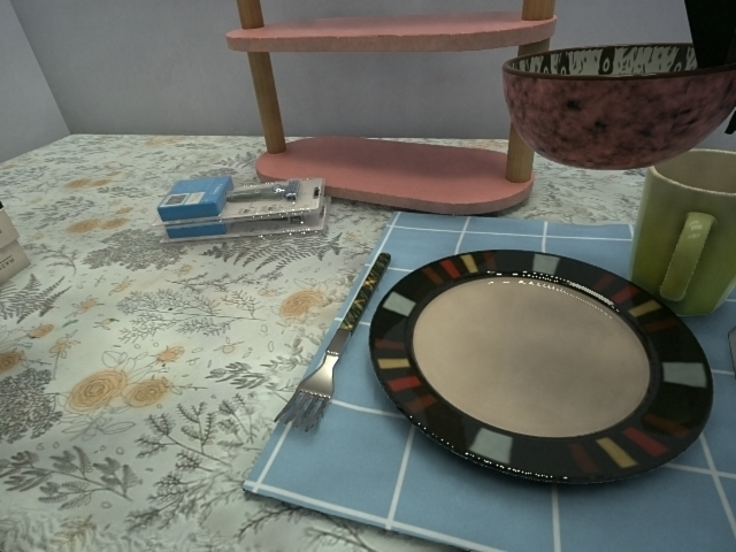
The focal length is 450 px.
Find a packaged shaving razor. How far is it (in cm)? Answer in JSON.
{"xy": [260, 202], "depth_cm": 52.6}
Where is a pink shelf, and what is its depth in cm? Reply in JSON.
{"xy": [368, 177], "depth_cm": 57.6}
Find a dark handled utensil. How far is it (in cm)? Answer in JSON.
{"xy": [323, 377], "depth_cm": 31.6}
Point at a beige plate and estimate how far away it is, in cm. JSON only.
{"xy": [629, 393], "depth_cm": 28.3}
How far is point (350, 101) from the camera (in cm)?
78.6
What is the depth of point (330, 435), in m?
0.282
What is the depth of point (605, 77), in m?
0.193
